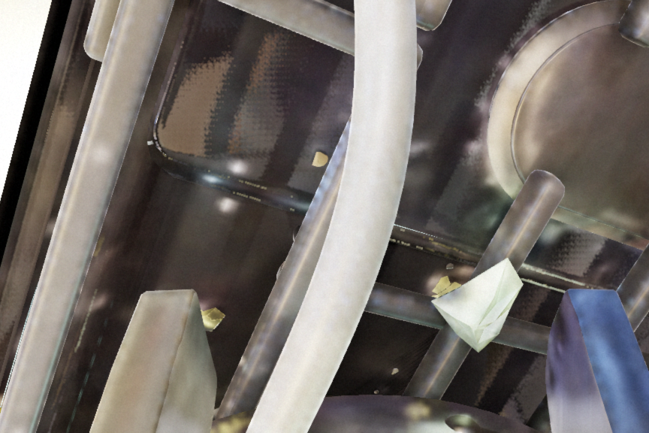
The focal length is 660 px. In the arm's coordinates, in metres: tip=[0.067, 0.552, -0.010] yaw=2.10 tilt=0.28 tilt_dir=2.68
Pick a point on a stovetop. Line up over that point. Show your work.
Stovetop: at (95, 164)
Where the gripper would land: (361, 274)
Gap right in the image ≈ -0.050 m
Gap up in the image ≈ -0.001 m
Image right, in the arm's axes = (cos(yaw), sin(yaw)) = (cos(2.10), sin(2.10)) = (-0.505, 0.863)
Image up, in the arm's axes = (-sin(yaw), cos(yaw)) = (-0.863, -0.505)
Move = gap right × image right + gap up × image up = -0.050 × (-0.505, 0.863) + (-0.001) × (-0.863, -0.505) = (0.026, -0.043) m
Target = tip + move = (0.067, 0.552) + (0.026, -0.043) = (0.093, 0.509) m
Distance to move = √(0.026² + (-0.043)²) = 0.050 m
Lined up before moving (within 0.02 m)? 0.050 ≥ 0.02, so no
